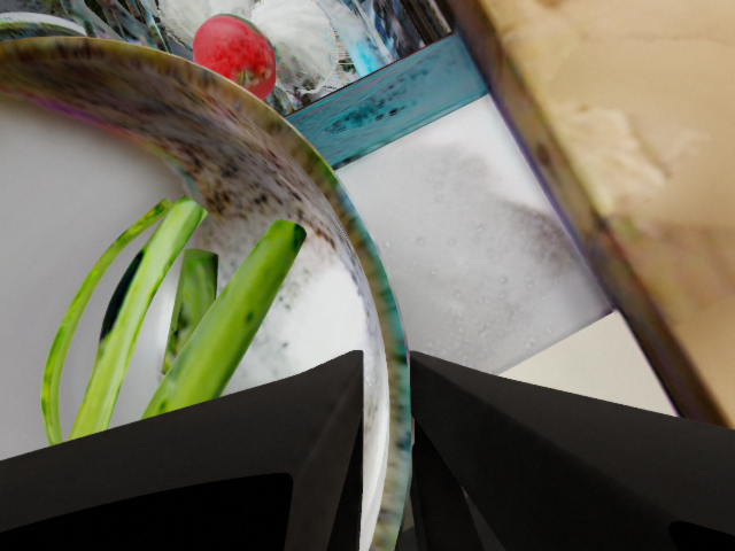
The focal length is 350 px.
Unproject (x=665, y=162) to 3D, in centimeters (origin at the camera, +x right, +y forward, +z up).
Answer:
(10.2, 11.9, 3.9)

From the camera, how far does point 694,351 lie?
0.111 meters

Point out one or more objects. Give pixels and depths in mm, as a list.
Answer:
- teal sink rack (343, 117): 155 mm
- green stalk (247, 307): 99 mm

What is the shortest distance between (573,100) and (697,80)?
0.043 m

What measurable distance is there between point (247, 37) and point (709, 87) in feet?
0.717

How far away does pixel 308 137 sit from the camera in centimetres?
15.5

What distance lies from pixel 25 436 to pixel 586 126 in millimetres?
229

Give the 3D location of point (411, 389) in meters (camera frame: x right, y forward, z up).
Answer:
(0.008, 0.061, -0.020)

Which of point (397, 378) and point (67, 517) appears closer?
point (67, 517)

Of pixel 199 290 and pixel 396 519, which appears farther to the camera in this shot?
pixel 199 290

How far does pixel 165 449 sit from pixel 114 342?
122 millimetres

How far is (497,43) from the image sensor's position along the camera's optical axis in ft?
0.435

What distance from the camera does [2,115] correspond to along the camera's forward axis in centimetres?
9.2

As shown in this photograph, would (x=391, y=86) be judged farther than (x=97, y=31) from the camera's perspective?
No

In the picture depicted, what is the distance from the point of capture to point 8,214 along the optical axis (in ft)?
0.380

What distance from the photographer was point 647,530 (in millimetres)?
13

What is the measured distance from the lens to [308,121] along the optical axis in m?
0.156

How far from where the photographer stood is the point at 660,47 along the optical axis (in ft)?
0.410
